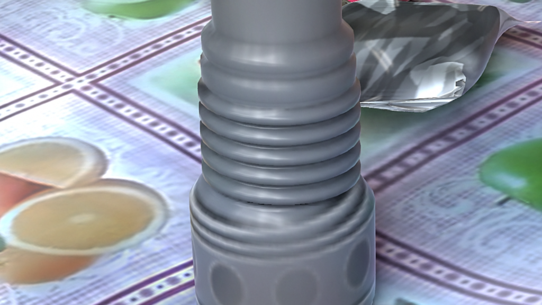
the camera and the surface at [324, 78] less than 30 cm apart? -> Nope.
In three-dimensional space, how far apart are the surface at [3, 119] and the surface at [116, 101] in centimetres? -> 3.8 cm
Nearer to camera: the surface at [116, 101], or the surface at [412, 204]? -> The nearer one is the surface at [412, 204].
